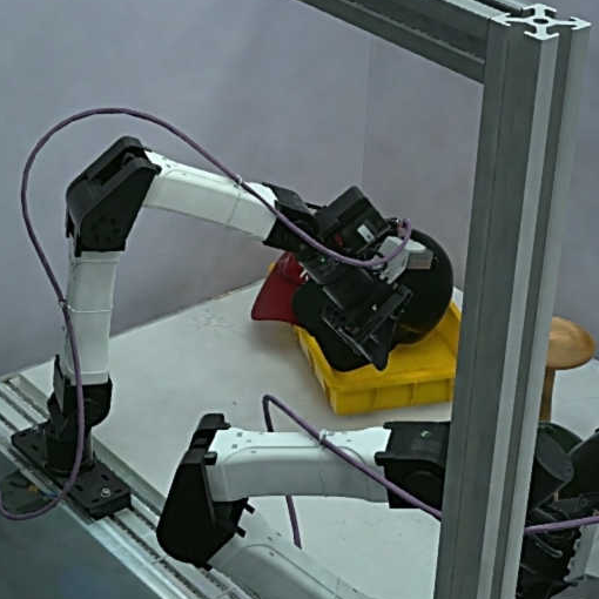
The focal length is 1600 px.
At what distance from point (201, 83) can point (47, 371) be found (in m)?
0.495

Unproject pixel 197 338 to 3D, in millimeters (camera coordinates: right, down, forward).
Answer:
(-156, 60, 2450)

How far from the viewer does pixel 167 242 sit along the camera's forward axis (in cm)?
252.9

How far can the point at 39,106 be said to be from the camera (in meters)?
2.262

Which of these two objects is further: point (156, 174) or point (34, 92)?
point (34, 92)

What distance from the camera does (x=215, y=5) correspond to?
7.827ft

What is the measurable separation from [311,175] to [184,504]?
3.870ft

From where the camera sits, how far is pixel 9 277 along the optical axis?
2.358 m

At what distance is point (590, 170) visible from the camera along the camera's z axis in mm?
2330

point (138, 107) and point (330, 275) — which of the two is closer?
point (330, 275)

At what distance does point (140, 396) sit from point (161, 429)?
0.089 metres

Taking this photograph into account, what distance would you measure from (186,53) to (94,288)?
55.0cm

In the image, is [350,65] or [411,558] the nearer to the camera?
[411,558]

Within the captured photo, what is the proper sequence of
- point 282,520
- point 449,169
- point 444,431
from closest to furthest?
1. point 444,431
2. point 282,520
3. point 449,169

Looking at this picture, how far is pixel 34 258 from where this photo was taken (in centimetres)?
237.2

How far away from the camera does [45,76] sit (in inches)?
88.47

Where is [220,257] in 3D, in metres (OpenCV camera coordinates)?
(-0.130, -0.068, 2.619)

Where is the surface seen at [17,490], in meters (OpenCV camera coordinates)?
(-0.373, 0.252, 2.102)

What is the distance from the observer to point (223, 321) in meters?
2.497

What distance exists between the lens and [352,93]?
2.649 m

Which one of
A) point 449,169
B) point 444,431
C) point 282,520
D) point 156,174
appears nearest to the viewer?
point 444,431

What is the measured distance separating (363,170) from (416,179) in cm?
13.6

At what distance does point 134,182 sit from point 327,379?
0.493 m
